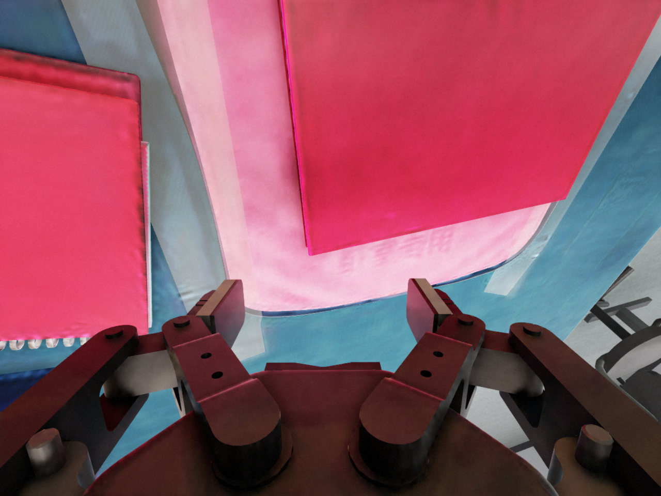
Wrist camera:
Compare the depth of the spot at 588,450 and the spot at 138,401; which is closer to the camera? The spot at 588,450.
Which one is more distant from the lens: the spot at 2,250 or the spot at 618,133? The spot at 618,133.
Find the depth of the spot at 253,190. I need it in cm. 19.9 centimetres.
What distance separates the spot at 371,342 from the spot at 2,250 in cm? 30.5 centimetres.
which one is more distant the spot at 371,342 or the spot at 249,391 The spot at 371,342.
